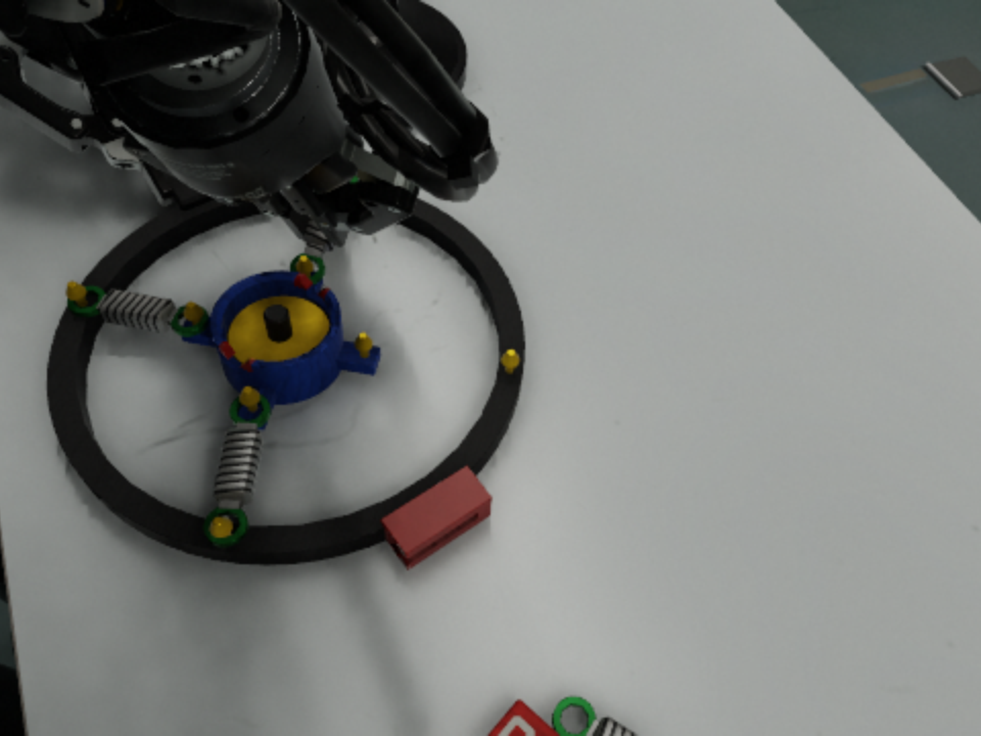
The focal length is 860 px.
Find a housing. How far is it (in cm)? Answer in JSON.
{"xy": [276, 283], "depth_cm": 43.2}
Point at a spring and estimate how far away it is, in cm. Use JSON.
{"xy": [238, 475], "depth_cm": 37.7}
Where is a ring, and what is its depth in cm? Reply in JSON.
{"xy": [417, 508], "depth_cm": 38.1}
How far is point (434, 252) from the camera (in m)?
0.492
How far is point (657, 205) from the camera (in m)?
0.533
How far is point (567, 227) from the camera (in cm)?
51.4
